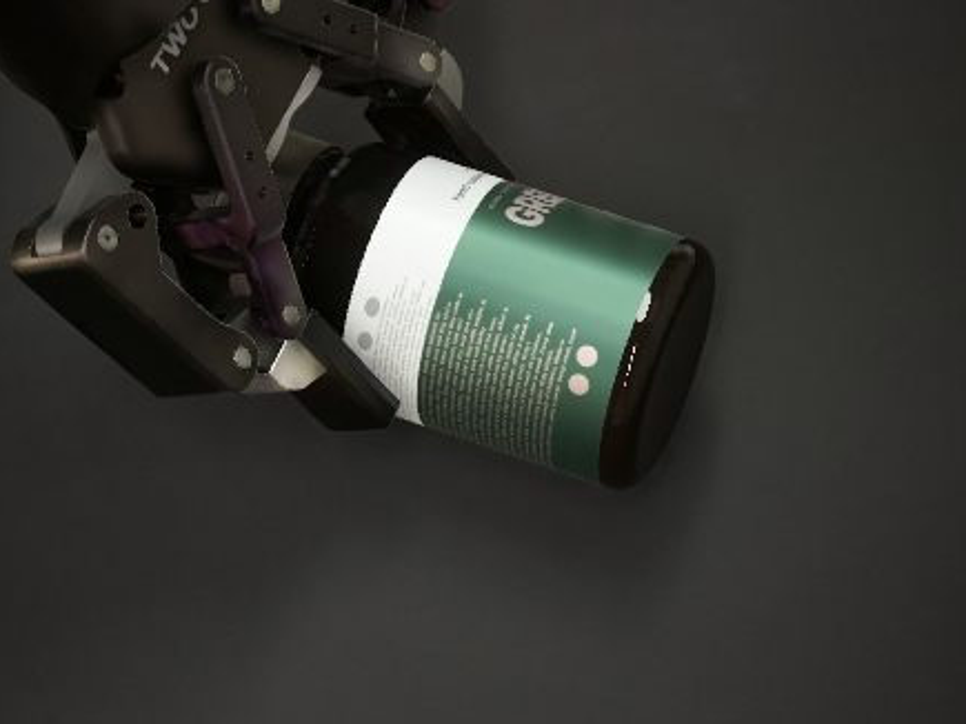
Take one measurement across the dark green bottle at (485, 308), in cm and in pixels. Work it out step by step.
Actual span ~ 6.3 cm
Endpoints: (444, 432), (526, 186)
Span in the image = sqrt((526 - 444)**2 + (432 - 186)**2) = 259 px
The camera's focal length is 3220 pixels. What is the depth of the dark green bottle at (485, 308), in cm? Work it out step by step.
Distance from the camera = focal length * actual span / span in the image = 3220 * 6.3 / 259 = 78.3 cm
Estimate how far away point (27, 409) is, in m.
0.83
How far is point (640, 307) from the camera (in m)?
0.75
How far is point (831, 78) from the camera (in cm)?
86.8
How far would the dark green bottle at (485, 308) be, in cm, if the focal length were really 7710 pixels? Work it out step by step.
Distance from the camera = focal length * actual span / span in the image = 7710 * 6.3 / 259 = 187.5 cm
